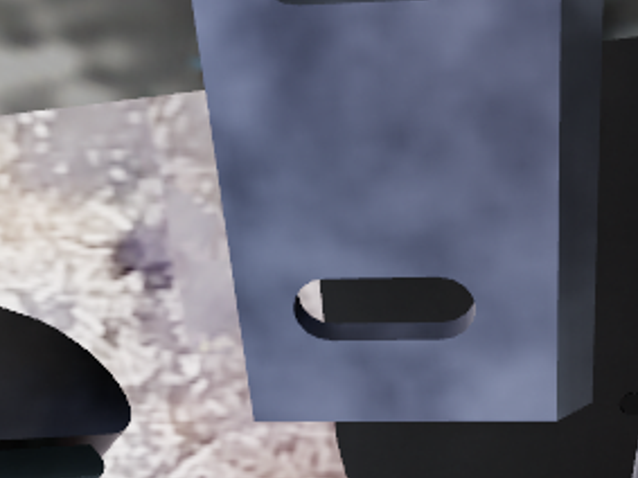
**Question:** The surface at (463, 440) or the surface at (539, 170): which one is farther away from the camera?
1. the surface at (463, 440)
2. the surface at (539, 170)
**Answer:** 1. the surface at (463, 440)

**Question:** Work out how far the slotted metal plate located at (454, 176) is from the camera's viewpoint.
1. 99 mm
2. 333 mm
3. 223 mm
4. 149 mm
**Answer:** 1. 99 mm

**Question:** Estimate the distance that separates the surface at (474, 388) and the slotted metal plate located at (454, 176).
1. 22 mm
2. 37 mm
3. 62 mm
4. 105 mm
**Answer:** 1. 22 mm

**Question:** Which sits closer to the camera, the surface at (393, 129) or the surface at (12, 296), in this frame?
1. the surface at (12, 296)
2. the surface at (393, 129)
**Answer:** 2. the surface at (393, 129)

